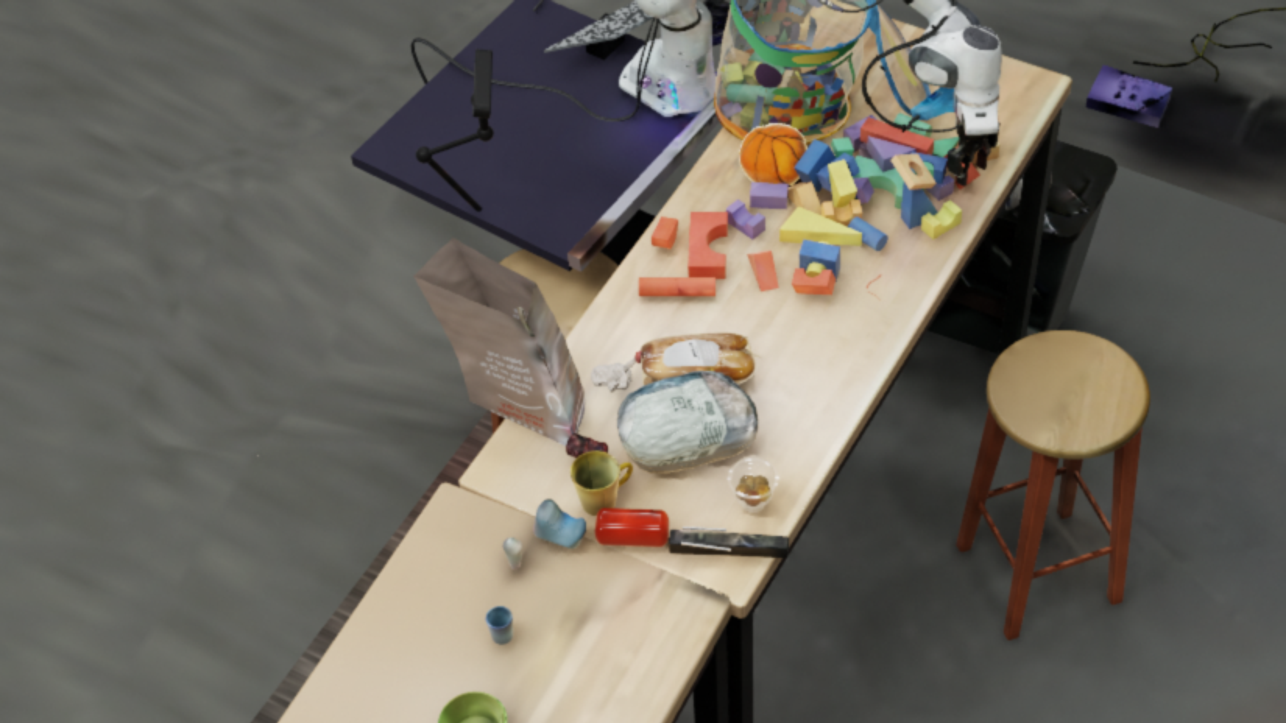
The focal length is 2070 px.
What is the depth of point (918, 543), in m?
4.909
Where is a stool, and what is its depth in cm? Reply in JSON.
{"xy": [1048, 396], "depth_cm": 429.1}
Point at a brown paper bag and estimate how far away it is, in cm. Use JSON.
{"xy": [498, 306], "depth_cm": 382.3}
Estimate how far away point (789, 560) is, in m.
4.896
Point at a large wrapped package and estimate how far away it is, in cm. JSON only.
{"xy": [708, 433], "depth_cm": 374.3}
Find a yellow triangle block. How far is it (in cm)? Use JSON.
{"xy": [800, 231], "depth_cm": 411.3}
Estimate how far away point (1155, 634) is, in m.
4.721
